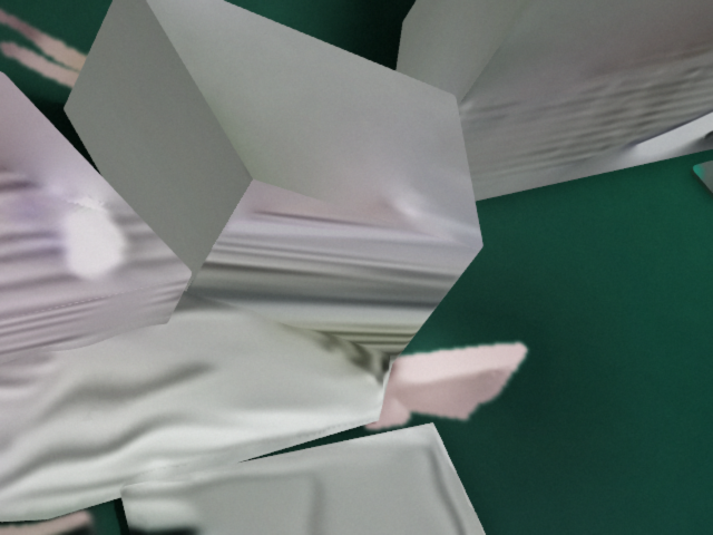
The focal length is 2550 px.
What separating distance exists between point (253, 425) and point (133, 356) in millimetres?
66

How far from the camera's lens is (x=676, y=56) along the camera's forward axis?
1259 mm

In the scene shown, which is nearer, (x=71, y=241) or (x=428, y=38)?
(x=71, y=241)

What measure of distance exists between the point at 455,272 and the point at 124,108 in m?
0.178

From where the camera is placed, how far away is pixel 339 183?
115.0 centimetres

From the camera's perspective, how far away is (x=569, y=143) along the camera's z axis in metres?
1.306

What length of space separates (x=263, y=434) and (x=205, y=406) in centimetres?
3.3

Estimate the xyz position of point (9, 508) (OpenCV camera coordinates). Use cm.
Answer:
(-15.5, 10.8, 114.2)

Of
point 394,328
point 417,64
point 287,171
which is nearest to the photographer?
point 287,171

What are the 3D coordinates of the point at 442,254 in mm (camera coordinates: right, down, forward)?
(39, -6, 1165)

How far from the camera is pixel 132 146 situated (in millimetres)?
1220

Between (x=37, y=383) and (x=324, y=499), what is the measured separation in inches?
5.68

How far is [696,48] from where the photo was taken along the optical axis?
1.261 meters

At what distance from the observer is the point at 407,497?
3.965ft

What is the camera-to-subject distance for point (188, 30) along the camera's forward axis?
116.3cm

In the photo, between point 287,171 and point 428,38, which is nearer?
point 287,171

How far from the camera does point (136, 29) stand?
117.9 cm

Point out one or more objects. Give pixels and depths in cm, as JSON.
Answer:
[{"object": "white cloth", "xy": [280, 383], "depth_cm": 121.0}]
